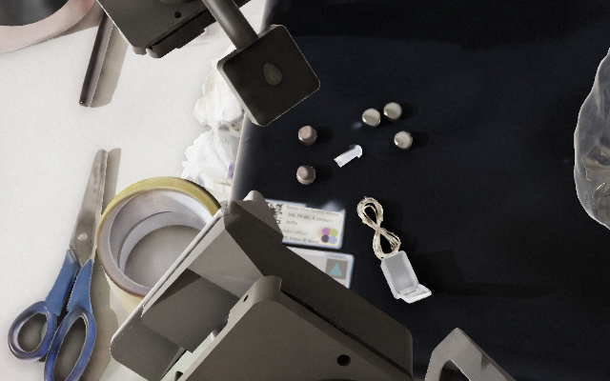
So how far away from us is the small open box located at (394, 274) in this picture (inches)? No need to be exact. 31
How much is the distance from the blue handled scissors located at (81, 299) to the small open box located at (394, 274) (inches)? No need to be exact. 11
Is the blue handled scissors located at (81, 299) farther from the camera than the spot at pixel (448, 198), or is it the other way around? blue handled scissors located at (81, 299)
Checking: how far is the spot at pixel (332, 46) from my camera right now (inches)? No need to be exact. 34
